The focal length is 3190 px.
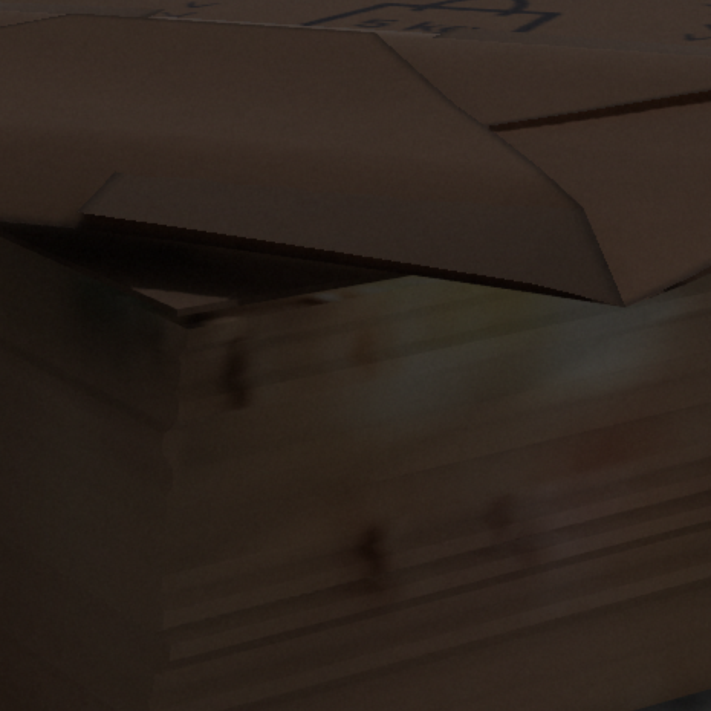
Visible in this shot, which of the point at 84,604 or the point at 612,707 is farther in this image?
the point at 612,707

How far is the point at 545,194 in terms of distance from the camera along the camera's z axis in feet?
1.630

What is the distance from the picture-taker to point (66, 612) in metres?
0.551

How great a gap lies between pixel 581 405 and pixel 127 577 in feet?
0.280

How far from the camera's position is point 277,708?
548mm

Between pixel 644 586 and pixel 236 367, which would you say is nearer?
pixel 236 367

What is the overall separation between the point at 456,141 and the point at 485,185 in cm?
3.0

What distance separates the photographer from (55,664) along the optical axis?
1.821ft

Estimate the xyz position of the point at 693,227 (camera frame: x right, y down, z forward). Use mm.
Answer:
(53, -20, 507)

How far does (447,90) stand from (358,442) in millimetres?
84

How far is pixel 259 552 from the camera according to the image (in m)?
0.527

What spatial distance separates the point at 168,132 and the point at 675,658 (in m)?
0.136

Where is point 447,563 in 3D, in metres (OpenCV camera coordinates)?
(0.016, 0.036, 0.550)

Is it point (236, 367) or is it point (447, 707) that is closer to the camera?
point (236, 367)

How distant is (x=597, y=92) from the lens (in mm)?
574

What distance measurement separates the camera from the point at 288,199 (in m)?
0.511

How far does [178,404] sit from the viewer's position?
50.5cm
